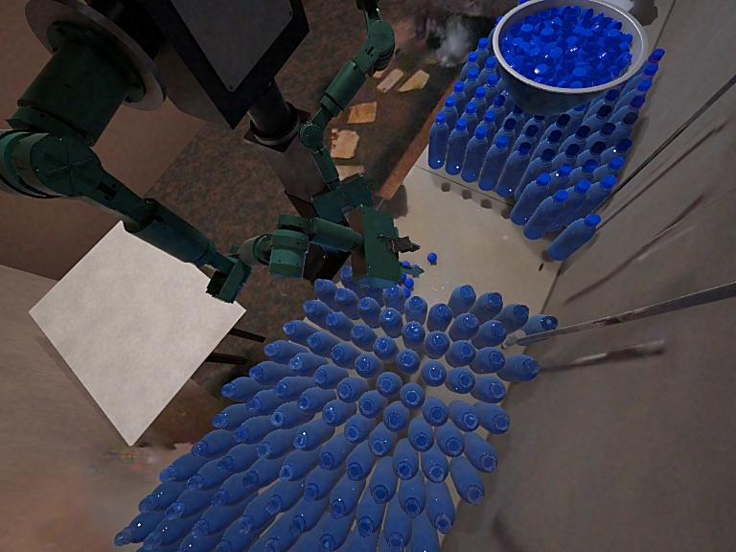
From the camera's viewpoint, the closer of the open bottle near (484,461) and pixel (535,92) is the open bottle near (484,461).
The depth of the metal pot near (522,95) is 0.727 m.
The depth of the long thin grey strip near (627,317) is 0.354 m.
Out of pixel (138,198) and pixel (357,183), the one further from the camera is pixel (357,183).
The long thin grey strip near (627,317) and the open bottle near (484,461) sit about 0.392 m from each other.
